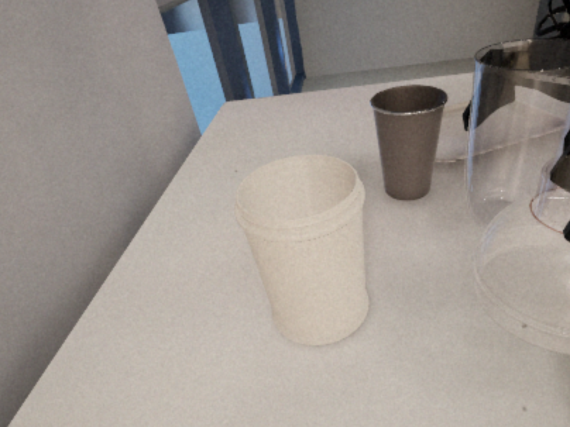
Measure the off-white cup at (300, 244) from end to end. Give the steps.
Actual size ≈ 16.8 cm
Endpoints: (298, 155), (303, 343)
Size in pixels = √((303 - 298)² + (343 - 155)²) = 188 px
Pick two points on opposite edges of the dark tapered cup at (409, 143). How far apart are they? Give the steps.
Actual size ≈ 14.4 cm
Endpoints: (409, 84), (409, 200)
Size in pixels = 200 - 84 = 116 px
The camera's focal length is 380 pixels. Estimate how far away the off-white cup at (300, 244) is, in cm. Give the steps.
Depth = focal length × actual size / size in pixels = 380 × 16.8 / 188 = 34.0 cm
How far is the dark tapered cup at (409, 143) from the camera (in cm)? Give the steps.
Depth = focal length × actual size / size in pixels = 380 × 14.4 / 116 = 47.2 cm
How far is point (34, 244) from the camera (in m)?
0.426
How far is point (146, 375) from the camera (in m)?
0.346
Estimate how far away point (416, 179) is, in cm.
47.8
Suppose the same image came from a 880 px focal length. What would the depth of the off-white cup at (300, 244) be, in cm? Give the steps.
Depth = focal length × actual size / size in pixels = 880 × 16.8 / 188 = 78.6 cm
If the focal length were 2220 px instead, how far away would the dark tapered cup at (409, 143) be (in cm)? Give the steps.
Depth = focal length × actual size / size in pixels = 2220 × 14.4 / 116 = 275.6 cm
